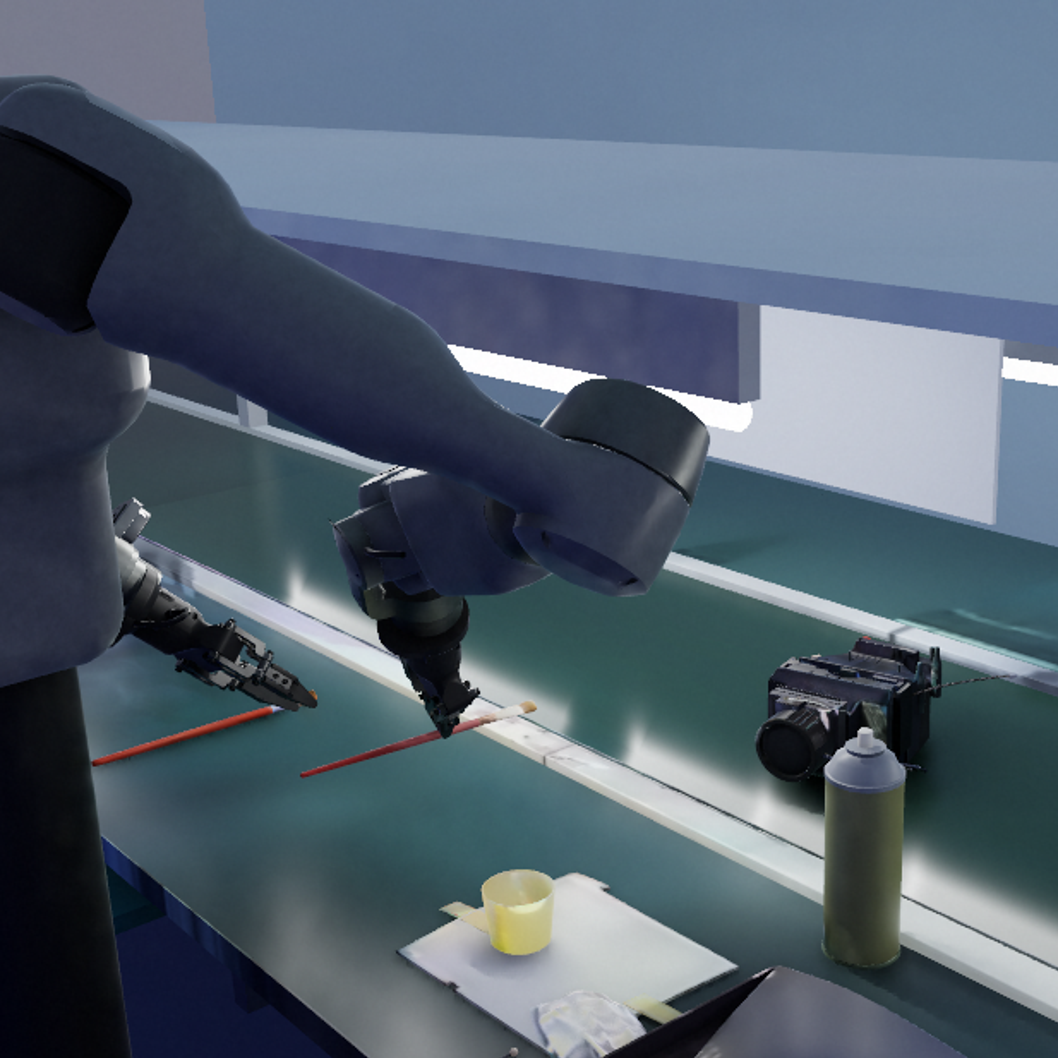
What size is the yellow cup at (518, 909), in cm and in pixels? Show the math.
Real size ≈ 7.4 cm
Opposite edges: (518, 869), (518, 954)
Apparent size = 954 - 869 = 85 px
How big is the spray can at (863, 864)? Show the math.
Real size ≈ 20.2 cm
Opposite edges: (861, 970), (866, 727)
Apparent size = √((866 - 861)² + (970 - 727)²) = 243 px
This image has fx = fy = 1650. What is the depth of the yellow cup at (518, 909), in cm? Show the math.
Depth = focal length · real size / apparent size = 1650 · 7.4 / 85 = 143.6 cm
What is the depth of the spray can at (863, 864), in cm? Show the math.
Depth = focal length · real size / apparent size = 1650 · 20.2 / 243 = 137.2 cm
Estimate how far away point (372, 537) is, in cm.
125.3
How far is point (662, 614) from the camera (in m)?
2.14
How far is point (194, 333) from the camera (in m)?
0.89
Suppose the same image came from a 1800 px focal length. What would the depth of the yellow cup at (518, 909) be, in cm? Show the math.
Depth = focal length · real size / apparent size = 1800 · 7.4 / 85 = 156.7 cm
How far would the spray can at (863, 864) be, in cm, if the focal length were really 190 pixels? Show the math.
Depth = focal length · real size / apparent size = 190 · 20.2 / 243 = 15.8 cm
